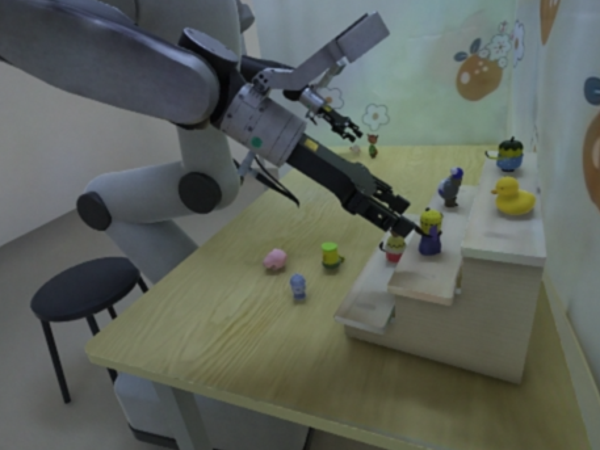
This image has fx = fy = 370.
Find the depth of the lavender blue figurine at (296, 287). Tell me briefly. Roughly 542 millimeters.
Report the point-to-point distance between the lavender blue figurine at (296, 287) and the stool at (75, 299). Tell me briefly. About 928 millimeters apart.
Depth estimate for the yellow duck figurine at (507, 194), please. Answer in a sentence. The camera is 354 millimeters from the yellow duck figurine at (507, 194).
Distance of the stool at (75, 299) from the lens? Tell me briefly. Close to 1147 millimeters.
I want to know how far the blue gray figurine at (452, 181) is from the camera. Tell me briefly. 501 millimeters or so.
